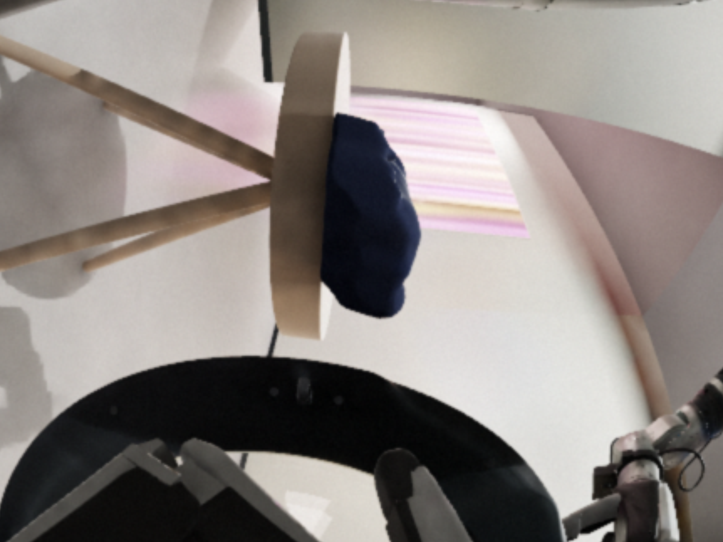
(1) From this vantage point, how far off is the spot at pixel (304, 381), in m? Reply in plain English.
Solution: Maybe 0.225 m.
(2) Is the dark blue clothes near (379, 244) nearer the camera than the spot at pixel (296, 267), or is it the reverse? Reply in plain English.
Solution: Closer: the dark blue clothes near (379, 244)
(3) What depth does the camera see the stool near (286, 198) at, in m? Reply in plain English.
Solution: It's roughly 0.260 m from the lens.
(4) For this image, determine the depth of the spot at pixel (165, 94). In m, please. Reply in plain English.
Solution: I'd estimate 0.771 m.
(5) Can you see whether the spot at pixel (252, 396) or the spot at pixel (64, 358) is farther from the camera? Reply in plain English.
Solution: The spot at pixel (64, 358) is farther.
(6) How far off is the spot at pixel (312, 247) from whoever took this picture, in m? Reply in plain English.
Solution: Depth: 0.273 m.
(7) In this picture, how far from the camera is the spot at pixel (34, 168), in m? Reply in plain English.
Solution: 0.409 m.
